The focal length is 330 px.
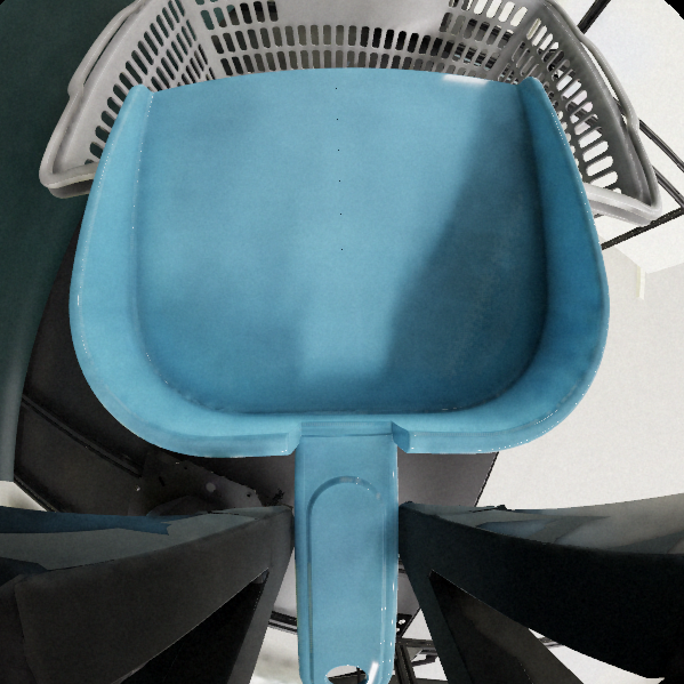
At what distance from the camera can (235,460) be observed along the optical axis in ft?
1.23

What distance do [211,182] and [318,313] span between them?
0.182ft

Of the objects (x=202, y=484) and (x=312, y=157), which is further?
(x=202, y=484)

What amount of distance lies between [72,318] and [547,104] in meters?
0.16

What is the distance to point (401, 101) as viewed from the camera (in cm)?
9.3

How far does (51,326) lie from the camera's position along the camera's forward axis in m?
0.37

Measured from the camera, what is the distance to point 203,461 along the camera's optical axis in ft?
1.22

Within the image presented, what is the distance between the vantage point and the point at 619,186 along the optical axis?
0.18m

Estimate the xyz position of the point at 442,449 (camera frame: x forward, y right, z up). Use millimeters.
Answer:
(62, 20, -21)

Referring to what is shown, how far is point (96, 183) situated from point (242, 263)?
55 millimetres

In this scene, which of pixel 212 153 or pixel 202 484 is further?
pixel 202 484

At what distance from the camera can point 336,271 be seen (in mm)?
92

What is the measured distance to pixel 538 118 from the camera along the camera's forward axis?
8.5 centimetres

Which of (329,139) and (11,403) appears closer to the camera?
(329,139)

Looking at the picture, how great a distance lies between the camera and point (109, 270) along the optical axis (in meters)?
0.08

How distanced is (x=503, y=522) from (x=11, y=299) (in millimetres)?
564

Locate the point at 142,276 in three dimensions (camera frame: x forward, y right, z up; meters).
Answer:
(0.091, -0.063, 0.021)
